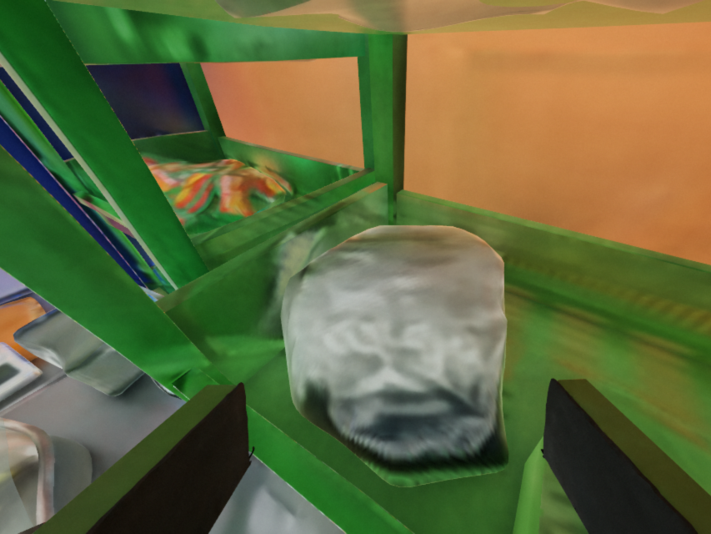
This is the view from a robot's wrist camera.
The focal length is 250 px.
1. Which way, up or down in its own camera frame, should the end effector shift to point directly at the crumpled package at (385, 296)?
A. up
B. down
A.
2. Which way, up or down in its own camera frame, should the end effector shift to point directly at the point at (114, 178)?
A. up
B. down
A.
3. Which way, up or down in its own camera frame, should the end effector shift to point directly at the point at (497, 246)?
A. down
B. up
B.
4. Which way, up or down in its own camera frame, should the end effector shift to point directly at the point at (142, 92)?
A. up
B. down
A.
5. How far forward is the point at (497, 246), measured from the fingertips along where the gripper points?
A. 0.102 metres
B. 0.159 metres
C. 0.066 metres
A.
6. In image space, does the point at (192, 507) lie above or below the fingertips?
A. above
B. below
B.
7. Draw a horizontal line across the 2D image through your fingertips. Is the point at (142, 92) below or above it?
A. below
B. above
B.
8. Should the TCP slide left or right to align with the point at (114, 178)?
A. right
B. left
B.
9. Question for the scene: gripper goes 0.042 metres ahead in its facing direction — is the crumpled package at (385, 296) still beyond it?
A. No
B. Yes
A.
